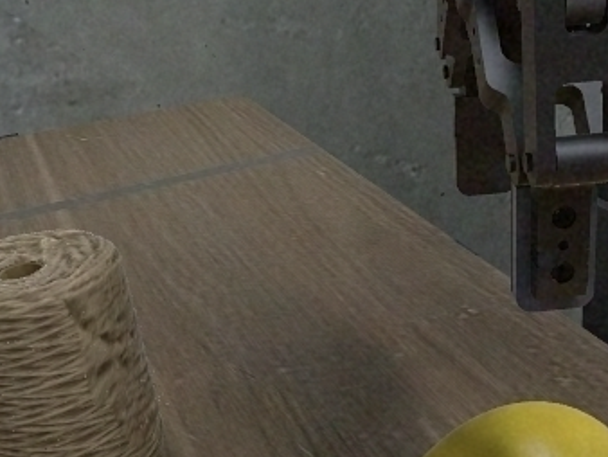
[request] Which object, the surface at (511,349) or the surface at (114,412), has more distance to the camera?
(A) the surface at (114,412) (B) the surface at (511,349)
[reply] (B)
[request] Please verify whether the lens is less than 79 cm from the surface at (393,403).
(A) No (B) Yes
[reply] (B)
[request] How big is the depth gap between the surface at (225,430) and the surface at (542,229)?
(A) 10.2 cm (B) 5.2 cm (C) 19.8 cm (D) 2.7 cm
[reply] (C)
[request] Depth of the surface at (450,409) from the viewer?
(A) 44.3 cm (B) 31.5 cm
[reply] (A)
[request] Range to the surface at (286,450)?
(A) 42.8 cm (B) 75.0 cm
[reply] (A)
